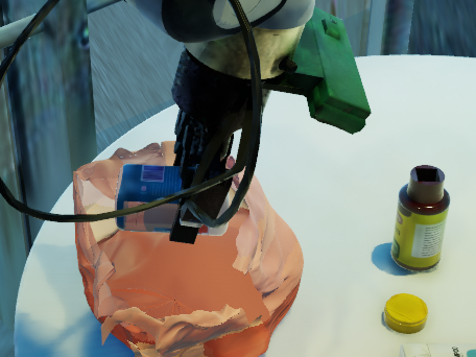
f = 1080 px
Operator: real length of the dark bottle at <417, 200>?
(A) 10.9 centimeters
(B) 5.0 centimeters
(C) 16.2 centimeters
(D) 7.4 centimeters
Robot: A
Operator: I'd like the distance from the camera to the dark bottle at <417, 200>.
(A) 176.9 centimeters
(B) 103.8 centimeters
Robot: B
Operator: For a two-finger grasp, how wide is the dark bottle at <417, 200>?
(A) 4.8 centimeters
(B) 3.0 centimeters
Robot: A
